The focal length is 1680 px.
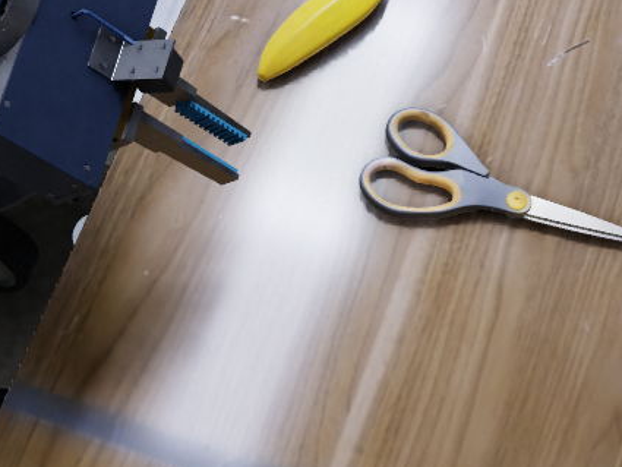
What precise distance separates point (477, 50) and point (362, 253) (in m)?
0.183

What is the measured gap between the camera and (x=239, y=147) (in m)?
1.176

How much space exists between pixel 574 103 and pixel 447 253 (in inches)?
6.01

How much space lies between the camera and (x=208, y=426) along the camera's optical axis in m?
1.093

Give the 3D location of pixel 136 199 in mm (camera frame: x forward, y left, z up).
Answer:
(1156, 120, 23)

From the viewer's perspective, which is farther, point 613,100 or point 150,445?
point 613,100

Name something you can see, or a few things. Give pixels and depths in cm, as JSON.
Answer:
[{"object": "yellow toy banana", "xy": [350, 8], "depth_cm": 119.1}]

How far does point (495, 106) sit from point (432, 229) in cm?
10.8

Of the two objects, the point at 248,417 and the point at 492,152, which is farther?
the point at 492,152

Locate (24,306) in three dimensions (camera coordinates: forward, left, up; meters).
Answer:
(2.045, 0.349, -0.089)

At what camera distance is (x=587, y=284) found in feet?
3.759

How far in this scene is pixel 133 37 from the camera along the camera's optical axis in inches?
39.22

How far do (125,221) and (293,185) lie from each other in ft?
0.390

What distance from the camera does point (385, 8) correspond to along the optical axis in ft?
4.026

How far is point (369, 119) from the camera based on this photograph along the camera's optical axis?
3.903 ft

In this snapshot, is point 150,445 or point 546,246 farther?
point 546,246

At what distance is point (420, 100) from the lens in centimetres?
119.8

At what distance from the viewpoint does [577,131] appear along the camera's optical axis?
1193mm
